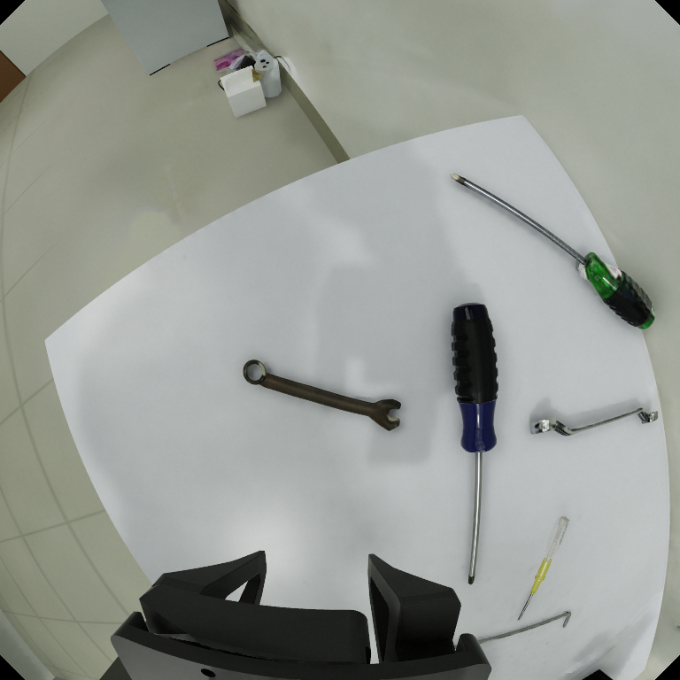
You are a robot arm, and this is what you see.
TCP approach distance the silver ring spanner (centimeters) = 7.7
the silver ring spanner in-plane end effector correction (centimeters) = 17.9 to the right and 5.4 up
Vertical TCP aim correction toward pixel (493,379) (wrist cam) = up
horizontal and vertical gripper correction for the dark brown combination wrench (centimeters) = 1.6 to the right and 8.0 up
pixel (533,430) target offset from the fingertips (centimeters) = 17.6 to the right, 5.0 up and 8.3 forward
